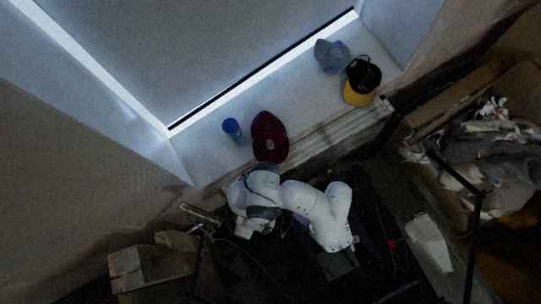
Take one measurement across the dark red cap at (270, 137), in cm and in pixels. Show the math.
Physical size ≈ 17.3 cm
Edges: (252, 140), (286, 135)
Size in the image = √((286 − 252)² + (140 − 135)²) = 34 px
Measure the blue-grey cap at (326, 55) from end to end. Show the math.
Physical size ≈ 19.7 cm
Edges: (313, 54), (350, 59)
Size in the image = √((350 − 313)² + (59 − 54)²) = 37 px
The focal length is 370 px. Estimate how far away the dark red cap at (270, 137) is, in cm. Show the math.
Depth = focal length × physical size ÷ size in the image = 370 × 17.3 ÷ 34 = 188.3 cm
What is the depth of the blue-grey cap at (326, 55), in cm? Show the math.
Depth = focal length × physical size ÷ size in the image = 370 × 19.7 ÷ 37 = 197.0 cm
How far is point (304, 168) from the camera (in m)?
2.225
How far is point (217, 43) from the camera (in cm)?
156.4
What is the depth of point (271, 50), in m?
1.885
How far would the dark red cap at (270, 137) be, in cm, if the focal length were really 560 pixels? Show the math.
Depth = focal length × physical size ÷ size in the image = 560 × 17.3 ÷ 34 = 284.9 cm
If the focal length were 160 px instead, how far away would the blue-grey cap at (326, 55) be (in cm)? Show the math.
Depth = focal length × physical size ÷ size in the image = 160 × 19.7 ÷ 37 = 85.2 cm
